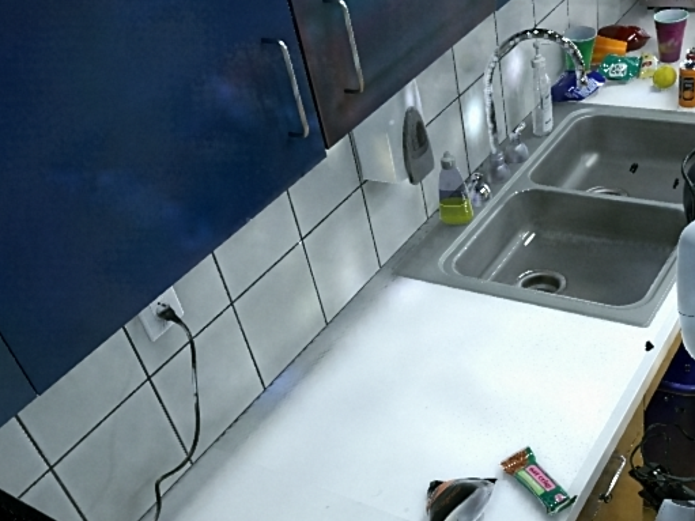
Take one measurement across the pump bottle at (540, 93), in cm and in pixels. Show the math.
Physical span ~ 22.3 cm
Opposite edges: (539, 42), (542, 135)
Span in the image = sqrt((542 - 539)**2 + (135 - 42)**2) = 93 px
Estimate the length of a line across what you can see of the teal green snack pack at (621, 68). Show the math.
Physical span ~ 10.7 cm
Opposite edges: (600, 66), (638, 70)
Span in the image = sqrt((638 - 600)**2 + (70 - 66)**2) = 38 px
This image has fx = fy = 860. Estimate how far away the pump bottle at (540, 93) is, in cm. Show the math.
Distance from the camera = focal length * physical span / span in the image = 860 * 22.3 / 93 = 206.2 cm
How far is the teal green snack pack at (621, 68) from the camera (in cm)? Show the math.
Distance from the camera = focal length * physical span / span in the image = 860 * 10.7 / 38 = 242.2 cm
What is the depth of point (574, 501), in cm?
126.7
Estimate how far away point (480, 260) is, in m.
1.904
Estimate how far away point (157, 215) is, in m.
0.800
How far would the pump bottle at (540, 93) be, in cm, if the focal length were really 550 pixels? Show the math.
Distance from the camera = focal length * physical span / span in the image = 550 * 22.3 / 93 = 131.9 cm
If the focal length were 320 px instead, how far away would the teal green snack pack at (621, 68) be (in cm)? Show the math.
Distance from the camera = focal length * physical span / span in the image = 320 * 10.7 / 38 = 90.1 cm
